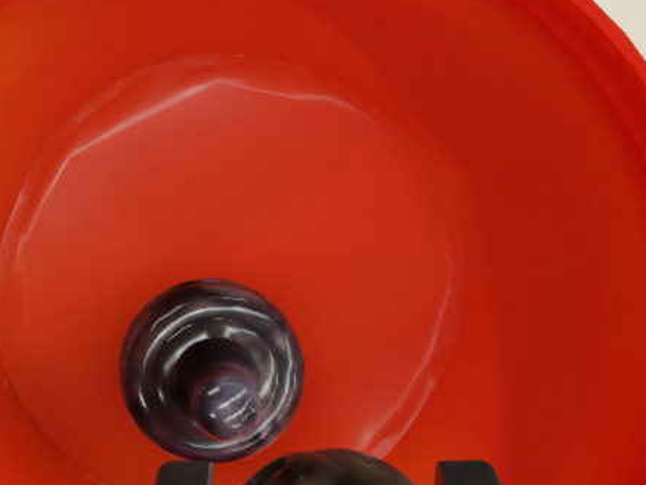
From where the picture was taken, the surface at (62, 365) is about 24.8cm away.
The surface at (507, 466) lies at a distance from the surface at (266, 58) of about 9.3cm.
The straight-line distance between the surface at (565, 25) and the dark pawn @ (221, 407) is 8.5cm.
The depth of the dark pawn @ (221, 407) is 21.2cm.
The z-distance from the camera to the surface at (612, 201) is 21.3cm.
Taking depth into account, the surface at (62, 365) and the surface at (36, 395) are 0.8cm apart.
Taking depth into account, the surface at (294, 76) and the surface at (612, 201) are 7.1cm apart.
Looking at the surface at (565, 25) and the surface at (266, 58), the one further back is the surface at (266, 58).
